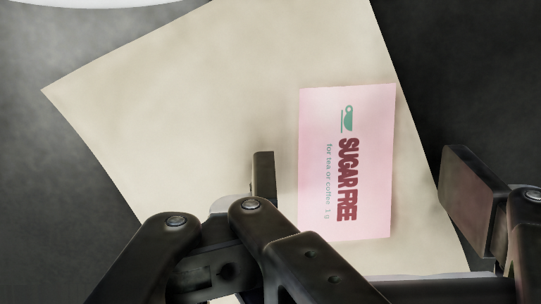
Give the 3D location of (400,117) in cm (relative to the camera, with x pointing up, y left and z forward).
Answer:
(1.2, -4.5, 16.3)

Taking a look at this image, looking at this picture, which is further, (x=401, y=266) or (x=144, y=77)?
(x=401, y=266)

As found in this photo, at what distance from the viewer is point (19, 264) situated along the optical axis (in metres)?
0.189

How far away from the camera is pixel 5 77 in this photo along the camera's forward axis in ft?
0.522

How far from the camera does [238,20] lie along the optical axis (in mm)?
150

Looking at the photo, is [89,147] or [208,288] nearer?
[208,288]

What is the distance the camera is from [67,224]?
7.16 inches

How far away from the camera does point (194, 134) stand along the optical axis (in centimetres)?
16.6

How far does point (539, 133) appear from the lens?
0.552 ft

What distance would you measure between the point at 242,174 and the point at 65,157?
64 millimetres

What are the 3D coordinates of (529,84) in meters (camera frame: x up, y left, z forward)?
(0.023, -0.088, 0.161)

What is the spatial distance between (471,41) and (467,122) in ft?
0.093

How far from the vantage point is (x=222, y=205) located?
0.434 ft

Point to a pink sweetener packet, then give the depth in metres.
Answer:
(333,139), 0.164 metres

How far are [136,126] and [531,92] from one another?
0.136m

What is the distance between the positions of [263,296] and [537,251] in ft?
0.210

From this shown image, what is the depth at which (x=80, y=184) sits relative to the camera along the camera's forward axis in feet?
0.574

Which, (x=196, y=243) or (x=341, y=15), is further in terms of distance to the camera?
(x=341, y=15)
